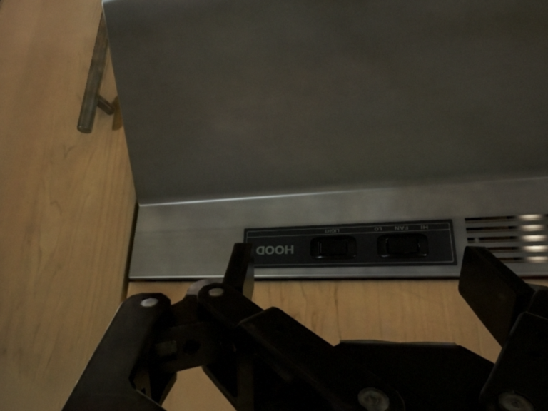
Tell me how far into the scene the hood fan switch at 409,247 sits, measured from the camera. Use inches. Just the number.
9.7

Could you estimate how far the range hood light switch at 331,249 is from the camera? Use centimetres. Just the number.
25.9

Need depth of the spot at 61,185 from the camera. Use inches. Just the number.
14.1

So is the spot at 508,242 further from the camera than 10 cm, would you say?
Yes

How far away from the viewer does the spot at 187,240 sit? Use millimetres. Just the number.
298

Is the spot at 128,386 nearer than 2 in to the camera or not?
No

